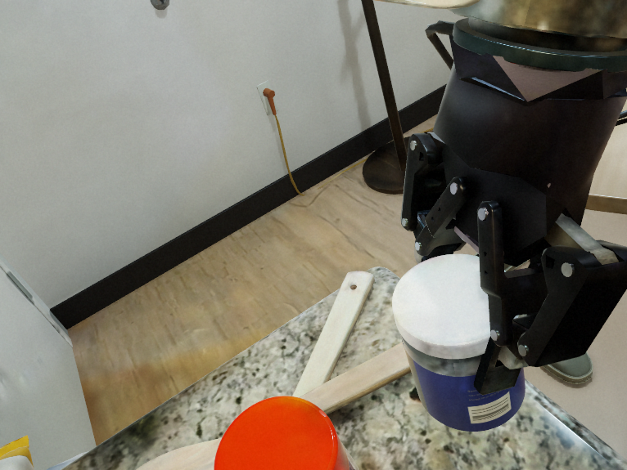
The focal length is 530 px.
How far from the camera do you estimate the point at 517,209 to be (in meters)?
0.229

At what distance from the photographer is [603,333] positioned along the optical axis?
1345 millimetres

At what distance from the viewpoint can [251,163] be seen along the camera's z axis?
2056mm

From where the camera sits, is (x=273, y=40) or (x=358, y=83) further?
(x=358, y=83)

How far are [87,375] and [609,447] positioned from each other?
68.32 inches

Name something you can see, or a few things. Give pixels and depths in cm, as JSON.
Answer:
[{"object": "wooden spoon", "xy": [314, 372], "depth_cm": 42.5}]

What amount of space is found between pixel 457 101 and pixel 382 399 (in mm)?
254

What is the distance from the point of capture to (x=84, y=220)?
1.827m

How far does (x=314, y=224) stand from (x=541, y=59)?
1858 mm

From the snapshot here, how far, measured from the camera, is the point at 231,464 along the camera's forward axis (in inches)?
8.85

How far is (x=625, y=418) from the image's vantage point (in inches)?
46.06

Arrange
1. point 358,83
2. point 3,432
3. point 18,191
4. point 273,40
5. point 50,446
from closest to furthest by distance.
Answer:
1. point 3,432
2. point 50,446
3. point 18,191
4. point 273,40
5. point 358,83

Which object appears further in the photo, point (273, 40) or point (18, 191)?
point (273, 40)

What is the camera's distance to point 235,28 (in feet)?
5.899

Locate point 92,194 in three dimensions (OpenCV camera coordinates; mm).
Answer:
(-753, -140, 1802)

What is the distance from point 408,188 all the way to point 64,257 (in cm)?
179.8

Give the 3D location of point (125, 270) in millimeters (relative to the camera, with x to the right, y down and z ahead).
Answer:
(-702, 132, 1973)

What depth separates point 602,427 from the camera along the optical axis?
46.09 inches
